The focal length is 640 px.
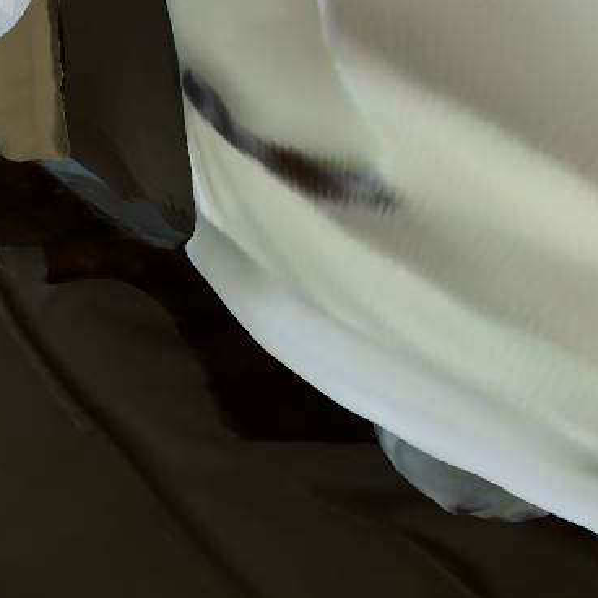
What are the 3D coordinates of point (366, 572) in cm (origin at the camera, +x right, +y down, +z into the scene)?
(4.0, 16.9, 37.0)

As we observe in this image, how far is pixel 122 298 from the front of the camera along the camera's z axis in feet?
1.596

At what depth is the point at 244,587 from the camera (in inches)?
14.25

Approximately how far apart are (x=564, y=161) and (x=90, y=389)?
405 millimetres

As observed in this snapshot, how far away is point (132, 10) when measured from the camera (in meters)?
0.319

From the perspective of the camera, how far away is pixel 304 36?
9.8cm

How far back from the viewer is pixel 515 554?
358 mm

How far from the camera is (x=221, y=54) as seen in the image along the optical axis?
11.6cm

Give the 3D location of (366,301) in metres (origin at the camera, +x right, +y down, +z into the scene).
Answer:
(0.014, 0.001, 0.132)

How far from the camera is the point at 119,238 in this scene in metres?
0.510

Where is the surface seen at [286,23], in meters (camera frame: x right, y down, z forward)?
(-0.002, -0.045, 0.098)

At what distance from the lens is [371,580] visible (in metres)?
0.367

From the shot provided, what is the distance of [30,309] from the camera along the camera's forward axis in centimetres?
47.2
